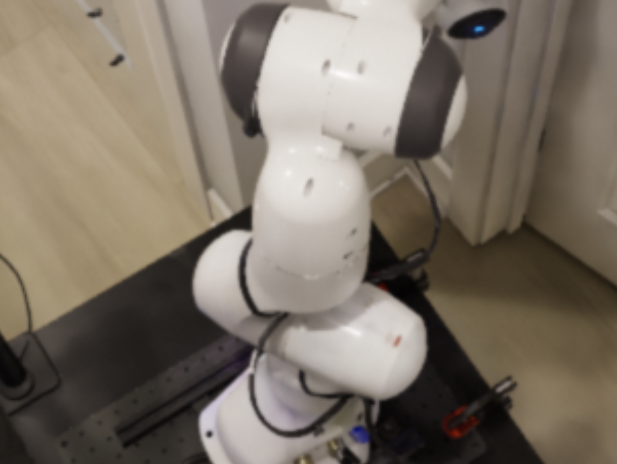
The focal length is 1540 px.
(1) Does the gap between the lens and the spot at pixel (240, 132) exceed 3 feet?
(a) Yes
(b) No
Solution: a
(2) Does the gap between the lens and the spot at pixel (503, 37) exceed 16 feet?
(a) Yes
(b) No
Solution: b
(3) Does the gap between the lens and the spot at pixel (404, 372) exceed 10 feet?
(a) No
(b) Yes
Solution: a
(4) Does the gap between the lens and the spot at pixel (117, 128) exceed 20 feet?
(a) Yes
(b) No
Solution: b
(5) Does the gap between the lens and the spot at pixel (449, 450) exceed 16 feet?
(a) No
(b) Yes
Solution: a
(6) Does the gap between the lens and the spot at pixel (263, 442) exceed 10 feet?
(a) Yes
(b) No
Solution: b
